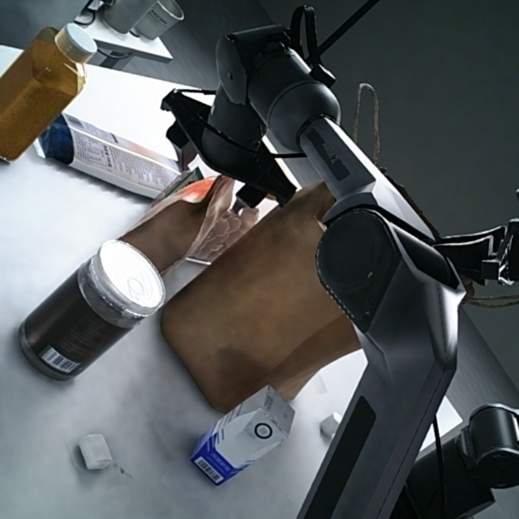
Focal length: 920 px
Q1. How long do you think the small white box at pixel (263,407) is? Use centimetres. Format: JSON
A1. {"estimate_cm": 11.0}

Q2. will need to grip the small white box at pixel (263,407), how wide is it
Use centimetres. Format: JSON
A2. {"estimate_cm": 5.5}

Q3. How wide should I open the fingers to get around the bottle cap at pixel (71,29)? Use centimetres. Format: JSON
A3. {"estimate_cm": 4.1}

